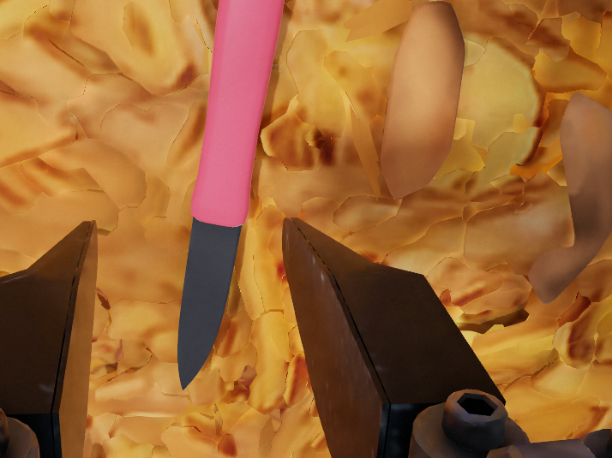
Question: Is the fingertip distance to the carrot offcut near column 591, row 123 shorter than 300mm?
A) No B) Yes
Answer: B)

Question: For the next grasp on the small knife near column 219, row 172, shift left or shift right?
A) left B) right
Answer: B)

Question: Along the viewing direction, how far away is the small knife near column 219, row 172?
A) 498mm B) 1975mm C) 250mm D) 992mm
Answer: C)

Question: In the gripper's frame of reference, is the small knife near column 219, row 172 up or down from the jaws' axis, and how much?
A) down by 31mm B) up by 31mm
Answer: A)

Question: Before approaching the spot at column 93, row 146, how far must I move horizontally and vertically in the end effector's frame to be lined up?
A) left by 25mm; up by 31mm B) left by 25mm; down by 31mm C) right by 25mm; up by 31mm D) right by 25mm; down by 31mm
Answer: B)

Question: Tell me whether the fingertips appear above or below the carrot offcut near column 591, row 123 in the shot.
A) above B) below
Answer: B)

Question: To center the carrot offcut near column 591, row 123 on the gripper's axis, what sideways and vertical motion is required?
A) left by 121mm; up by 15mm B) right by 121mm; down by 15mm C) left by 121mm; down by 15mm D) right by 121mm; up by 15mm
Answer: B)

